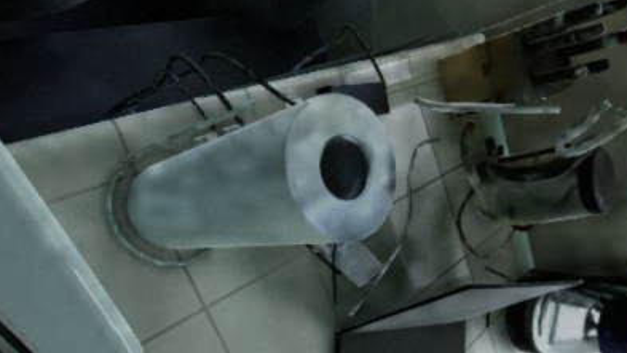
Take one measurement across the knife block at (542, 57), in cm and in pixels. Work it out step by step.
Real size ≈ 10.5 cm
Opposite edges: (530, 24), (556, 93)
Size in pixels = √((556 − 530)² + (93 − 24)²) = 74 px
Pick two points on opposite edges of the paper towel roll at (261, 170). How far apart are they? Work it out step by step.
Real size ≈ 8.6 cm
Opposite edges: (259, 119), (264, 245)
Size in pixels = √((264 − 259)² + (245 − 119)²) = 126 px
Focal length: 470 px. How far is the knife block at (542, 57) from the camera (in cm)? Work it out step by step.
Distance from the camera = focal length × real size ÷ size in pixels = 470 × 10.5 ÷ 74 = 66.7 cm
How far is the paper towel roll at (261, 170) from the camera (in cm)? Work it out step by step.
Distance from the camera = focal length × real size ÷ size in pixels = 470 × 8.6 ÷ 126 = 32.1 cm
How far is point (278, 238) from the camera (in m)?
0.307
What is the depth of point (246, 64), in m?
0.906
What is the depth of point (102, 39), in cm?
73.5
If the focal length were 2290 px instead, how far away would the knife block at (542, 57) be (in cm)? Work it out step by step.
Distance from the camera = focal length × real size ÷ size in pixels = 2290 × 10.5 ÷ 74 = 324.9 cm
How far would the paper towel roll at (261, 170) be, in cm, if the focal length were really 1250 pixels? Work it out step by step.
Distance from the camera = focal length × real size ÷ size in pixels = 1250 × 8.6 ÷ 126 = 85.3 cm
